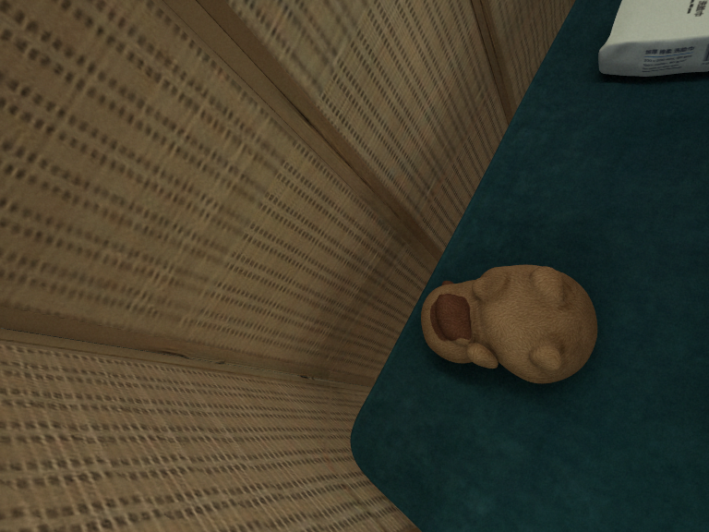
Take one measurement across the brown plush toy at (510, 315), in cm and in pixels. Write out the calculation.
Physical size ≈ 12.4 cm
Edges: (499, 361), (524, 265)
Size in pixels = √((524 - 499)² + (361 - 265)²) = 99 px
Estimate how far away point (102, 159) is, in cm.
50.2
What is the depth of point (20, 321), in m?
0.523
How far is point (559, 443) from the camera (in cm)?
47.6
